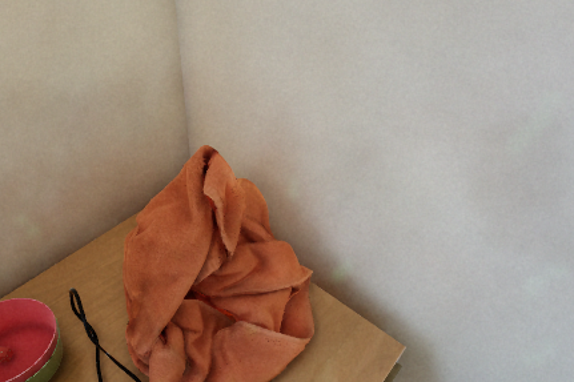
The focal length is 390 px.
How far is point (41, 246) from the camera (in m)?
0.617
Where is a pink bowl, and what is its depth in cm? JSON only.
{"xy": [29, 352], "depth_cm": 50.8}
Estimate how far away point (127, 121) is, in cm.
61.8
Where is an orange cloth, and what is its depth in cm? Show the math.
Position in the image: (216, 280)
Endpoints: (125, 336), (274, 238)
Size in pixels = sqrt((274 - 125)^2 + (336 - 238)^2) = 178 px
Actual size: about 23.5 cm
Depth = focal length * actual size / size in pixels = 390 * 23.5 / 178 = 51.5 cm
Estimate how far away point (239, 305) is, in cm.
51.7
